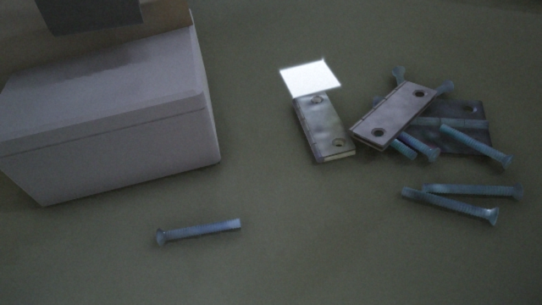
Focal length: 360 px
For this image, determine the depth of the silver metal hinge at pixel [400, 104]. I need it in inches. Roughly is fine. Say it as you would aloud.
Answer:
seven inches
Find how much deeper the point at [409, 29] is than the loose silver screw at pixel [228, 224] in this image. I need it in inches. Roughly is fine. Say it as you would aloud.
Answer:
four inches
Could you work out the distance between the folded hinge at pixel [312, 119] and the white box at pixel [50, 119] (inches)? Roughly is fine. Say it as you would aloud.
Answer:
four inches
From where this photo was taken, how far away is the white box at pixel [50, 119] (inches)? Roughly is fine. Say it as you would aloud.
Answer:
five inches
I need to know: is the folded hinge at pixel [312, 119] nearer the camera than the point at [8, 296] is?
Answer:
no
